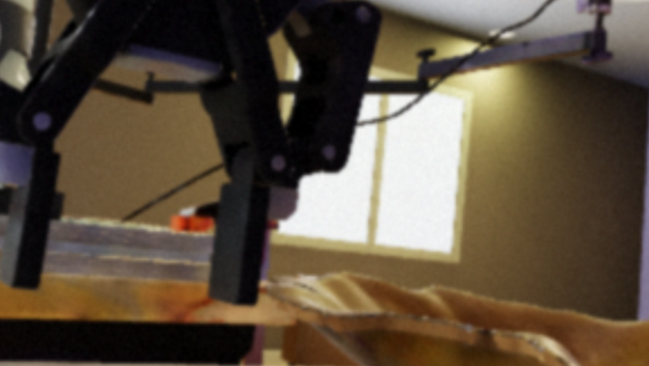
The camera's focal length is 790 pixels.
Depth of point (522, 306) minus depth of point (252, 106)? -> 21.8 centimeters
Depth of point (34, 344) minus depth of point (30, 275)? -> 34.9 centimeters
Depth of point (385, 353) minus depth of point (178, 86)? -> -116.6 centimeters
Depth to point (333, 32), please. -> 25.4 centimeters
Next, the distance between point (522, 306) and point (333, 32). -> 25.4 centimeters
